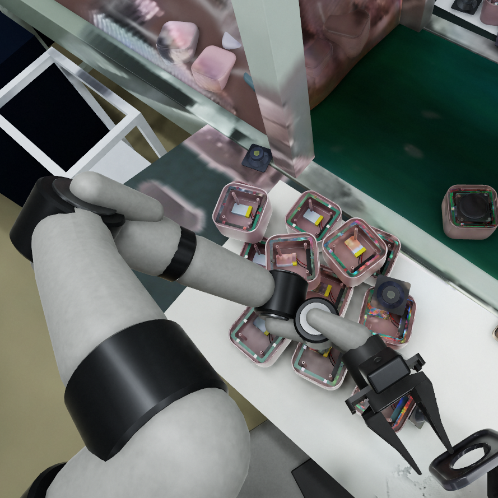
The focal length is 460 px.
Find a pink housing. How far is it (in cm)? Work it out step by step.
Location: (349, 257)
Opposite edges: (335, 229), (373, 273)
Size in pixels = √((373 − 335)² + (273 − 229)²) = 58 px
Actual size ≈ 9.1 cm
Distance = focal length × actual size ÷ size in pixels = 460 × 9.1 ÷ 58 = 72.2 cm
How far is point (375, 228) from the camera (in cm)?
78.8
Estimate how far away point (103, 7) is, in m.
1.113
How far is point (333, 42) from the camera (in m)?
0.950
